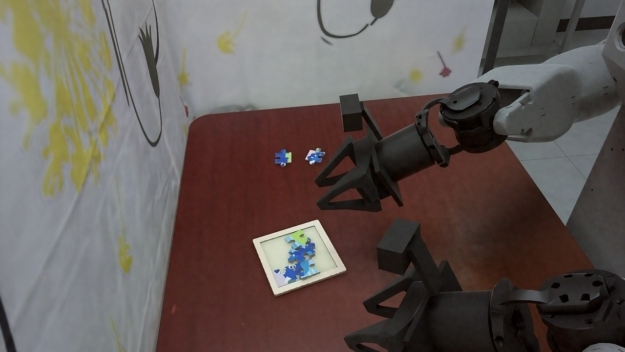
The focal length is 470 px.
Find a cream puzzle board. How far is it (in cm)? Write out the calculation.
Location: (324, 253)
Opposite edges: (263, 268), (332, 244)
Size in pixels = √((332 − 263)² + (268 − 244)²) = 73 px
True size ≈ 10.8 cm
Depth = focal length × true size ÷ size in pixels = 470 × 10.8 ÷ 73 = 69.5 cm
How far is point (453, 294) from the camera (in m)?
0.408
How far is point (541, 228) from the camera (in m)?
0.722
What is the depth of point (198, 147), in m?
0.903
